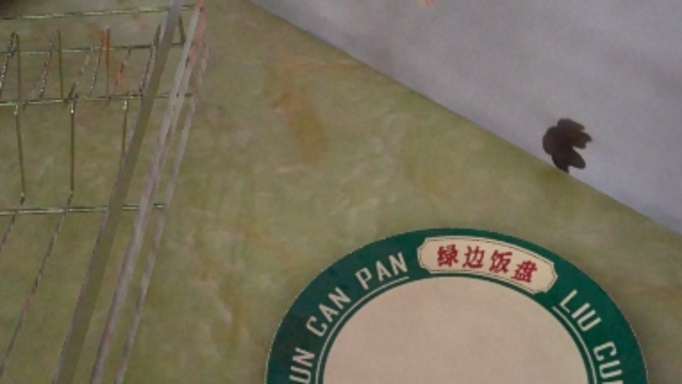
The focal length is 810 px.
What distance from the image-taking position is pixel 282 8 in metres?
0.652

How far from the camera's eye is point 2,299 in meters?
0.470

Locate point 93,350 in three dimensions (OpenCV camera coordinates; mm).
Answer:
(-134, 86, 437)

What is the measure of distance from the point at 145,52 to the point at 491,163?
29.5 centimetres

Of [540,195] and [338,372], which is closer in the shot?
[338,372]

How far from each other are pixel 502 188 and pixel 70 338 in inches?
11.28

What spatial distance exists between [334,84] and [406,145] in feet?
0.285

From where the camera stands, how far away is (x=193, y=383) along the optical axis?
416 mm

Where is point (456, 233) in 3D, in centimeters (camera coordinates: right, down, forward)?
(6.4, 2.3, 44.8)

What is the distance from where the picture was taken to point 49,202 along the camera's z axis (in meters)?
0.526

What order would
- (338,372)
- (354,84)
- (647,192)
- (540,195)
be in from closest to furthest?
(338,372), (647,192), (540,195), (354,84)

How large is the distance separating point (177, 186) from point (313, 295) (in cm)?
14.6

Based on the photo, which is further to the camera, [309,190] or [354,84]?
[354,84]

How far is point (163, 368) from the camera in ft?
1.391

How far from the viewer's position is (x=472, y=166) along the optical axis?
0.513 metres

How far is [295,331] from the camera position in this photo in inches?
16.25

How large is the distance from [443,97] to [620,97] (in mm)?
143

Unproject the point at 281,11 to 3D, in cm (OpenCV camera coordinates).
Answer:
(-4.8, -14.5, 65.6)

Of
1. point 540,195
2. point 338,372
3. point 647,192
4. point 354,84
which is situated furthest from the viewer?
point 354,84

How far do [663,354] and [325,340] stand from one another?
17.1cm

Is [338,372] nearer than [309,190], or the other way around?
[338,372]

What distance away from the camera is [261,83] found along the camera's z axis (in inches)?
23.57

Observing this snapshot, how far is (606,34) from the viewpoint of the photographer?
0.426 m
